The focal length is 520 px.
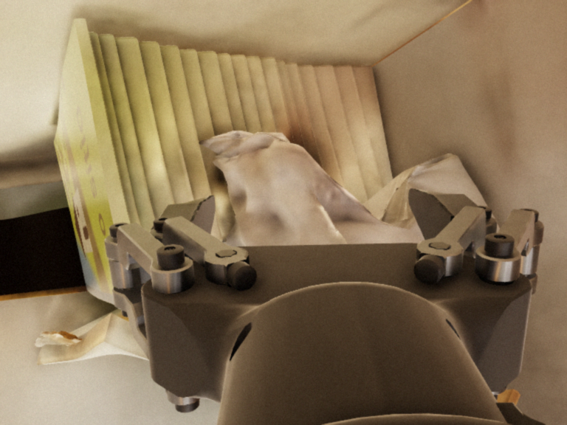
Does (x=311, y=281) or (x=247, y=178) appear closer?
(x=311, y=281)

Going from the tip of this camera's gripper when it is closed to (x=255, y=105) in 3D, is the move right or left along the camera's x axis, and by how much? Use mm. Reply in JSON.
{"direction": "left", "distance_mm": 29}

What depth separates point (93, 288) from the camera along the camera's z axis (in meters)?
0.358

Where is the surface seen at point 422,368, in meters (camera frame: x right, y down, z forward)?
(0.019, 0.022, 0.072)

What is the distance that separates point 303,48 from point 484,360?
0.885 feet

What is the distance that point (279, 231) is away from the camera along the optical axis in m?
0.258

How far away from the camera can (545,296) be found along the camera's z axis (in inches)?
11.41

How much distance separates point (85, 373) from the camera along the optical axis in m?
0.638

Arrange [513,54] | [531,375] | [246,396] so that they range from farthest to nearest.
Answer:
[531,375] → [513,54] → [246,396]

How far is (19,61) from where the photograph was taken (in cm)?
27.7

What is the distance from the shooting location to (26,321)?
2.028 feet

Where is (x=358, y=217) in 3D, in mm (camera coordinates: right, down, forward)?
(38, 2, 262)

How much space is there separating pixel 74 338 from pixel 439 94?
1.322ft

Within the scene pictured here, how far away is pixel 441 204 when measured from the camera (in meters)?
0.184

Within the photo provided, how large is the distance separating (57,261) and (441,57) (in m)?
0.328

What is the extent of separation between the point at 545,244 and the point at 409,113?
5.17 inches

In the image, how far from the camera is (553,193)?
275mm

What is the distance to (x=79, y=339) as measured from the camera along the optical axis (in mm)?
506

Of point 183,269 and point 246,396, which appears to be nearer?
point 246,396

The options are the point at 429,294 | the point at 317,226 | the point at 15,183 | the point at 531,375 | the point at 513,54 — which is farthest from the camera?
the point at 15,183

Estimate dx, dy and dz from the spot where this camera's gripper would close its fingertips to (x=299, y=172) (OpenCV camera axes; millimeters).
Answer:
(-5, -11, 8)

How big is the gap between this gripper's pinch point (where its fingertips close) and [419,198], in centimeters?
5.0

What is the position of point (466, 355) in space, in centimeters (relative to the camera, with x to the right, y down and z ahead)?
(3.0, 2.4, 8.6)

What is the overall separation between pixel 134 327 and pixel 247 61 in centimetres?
20.1

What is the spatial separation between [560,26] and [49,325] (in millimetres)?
605

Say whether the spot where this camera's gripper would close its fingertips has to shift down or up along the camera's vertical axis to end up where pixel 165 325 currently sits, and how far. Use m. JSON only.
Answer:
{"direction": "down", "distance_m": 0.033}

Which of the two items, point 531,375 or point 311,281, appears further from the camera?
point 531,375
